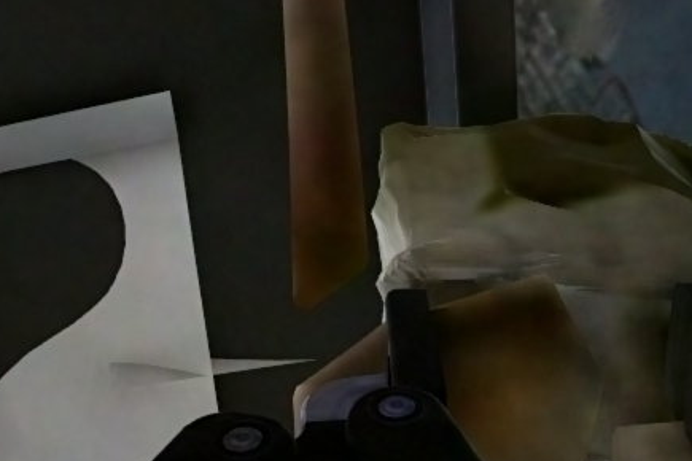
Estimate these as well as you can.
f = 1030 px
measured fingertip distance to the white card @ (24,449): 20.2 centimeters
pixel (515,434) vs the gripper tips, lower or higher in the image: lower
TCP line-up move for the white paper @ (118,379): left: 10.2 centimeters; down: 6.9 centimeters
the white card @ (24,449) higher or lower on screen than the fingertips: lower
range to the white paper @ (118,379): 30.2 centimeters
